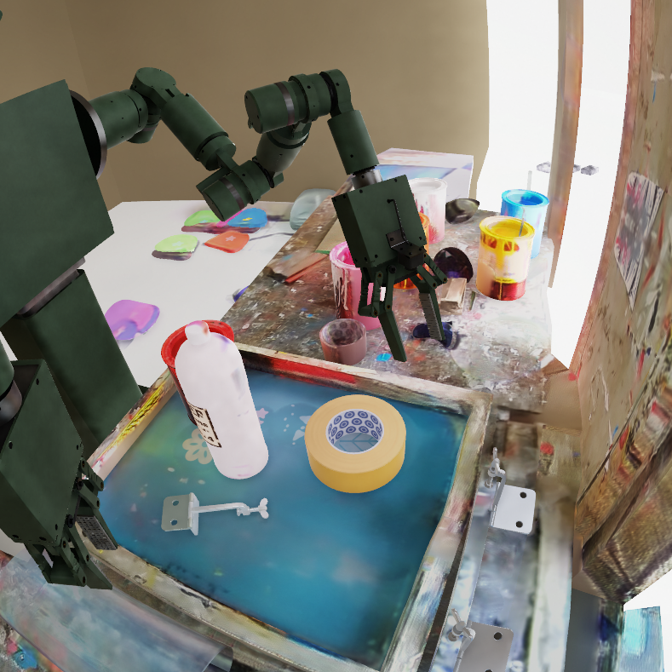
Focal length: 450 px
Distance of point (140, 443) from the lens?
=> 67.9 cm
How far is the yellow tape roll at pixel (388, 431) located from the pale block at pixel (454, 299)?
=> 37.7 cm
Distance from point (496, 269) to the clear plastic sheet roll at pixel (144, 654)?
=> 85.9 cm
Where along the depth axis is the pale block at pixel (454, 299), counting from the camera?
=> 87.6 cm
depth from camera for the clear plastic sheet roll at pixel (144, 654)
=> 35.2 cm
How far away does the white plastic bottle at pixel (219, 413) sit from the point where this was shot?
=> 52.5 cm
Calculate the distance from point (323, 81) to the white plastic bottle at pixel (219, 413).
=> 41.4 cm
